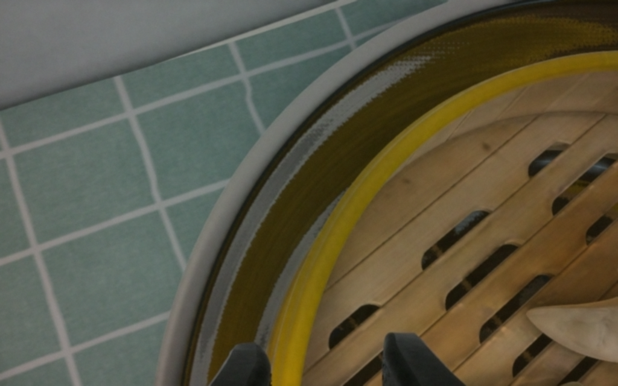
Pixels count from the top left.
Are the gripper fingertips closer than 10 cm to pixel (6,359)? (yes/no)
No

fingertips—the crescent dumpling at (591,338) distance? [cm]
About 10.8 cm

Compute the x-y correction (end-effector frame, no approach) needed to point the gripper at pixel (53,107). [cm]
10.0 cm to the left and 2.0 cm up

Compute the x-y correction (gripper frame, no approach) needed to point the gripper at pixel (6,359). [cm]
10.7 cm to the left and 5.8 cm down

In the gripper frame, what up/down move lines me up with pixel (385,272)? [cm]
1.9 cm down

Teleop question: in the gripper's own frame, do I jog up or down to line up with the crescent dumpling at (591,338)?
Down

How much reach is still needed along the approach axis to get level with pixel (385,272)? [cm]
About 8.8 cm

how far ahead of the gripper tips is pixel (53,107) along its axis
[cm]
About 15.8 cm

